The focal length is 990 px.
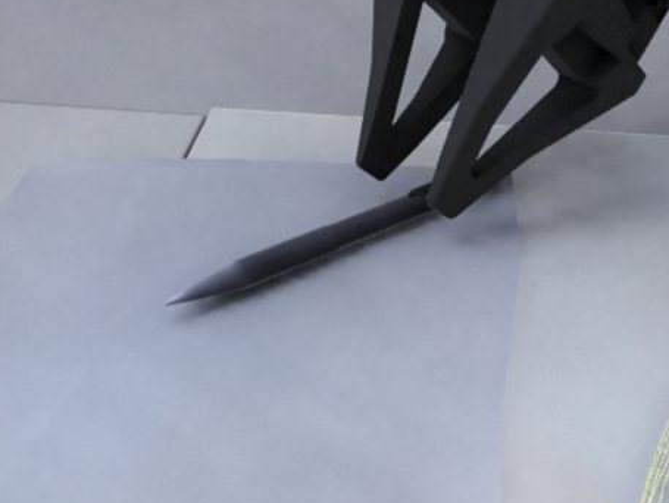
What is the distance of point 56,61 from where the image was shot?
47.5 cm

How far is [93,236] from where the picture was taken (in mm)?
325

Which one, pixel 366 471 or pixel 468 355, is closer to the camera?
pixel 366 471

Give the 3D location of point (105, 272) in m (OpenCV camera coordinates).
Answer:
(-0.070, 0.007, 0.305)

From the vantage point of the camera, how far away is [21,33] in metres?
0.506

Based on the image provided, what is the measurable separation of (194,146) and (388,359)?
0.490 feet

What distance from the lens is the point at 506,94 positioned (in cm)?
29.7

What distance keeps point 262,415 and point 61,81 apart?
258mm

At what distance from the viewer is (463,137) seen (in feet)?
0.989

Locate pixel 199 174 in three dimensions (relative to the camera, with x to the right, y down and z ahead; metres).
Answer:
(-0.049, -0.028, 0.361)

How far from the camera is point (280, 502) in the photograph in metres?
0.226

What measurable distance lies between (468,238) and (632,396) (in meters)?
0.084

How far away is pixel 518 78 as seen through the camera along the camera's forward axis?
29.4 centimetres

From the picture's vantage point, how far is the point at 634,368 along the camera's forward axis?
0.893 feet

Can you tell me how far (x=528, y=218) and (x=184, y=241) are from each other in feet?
0.384

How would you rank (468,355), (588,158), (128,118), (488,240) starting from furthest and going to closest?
(128,118) → (588,158) → (488,240) → (468,355)

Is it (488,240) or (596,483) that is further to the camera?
(488,240)

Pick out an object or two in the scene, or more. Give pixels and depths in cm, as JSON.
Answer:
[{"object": "dark pen", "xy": [340, 234], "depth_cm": 31.2}]
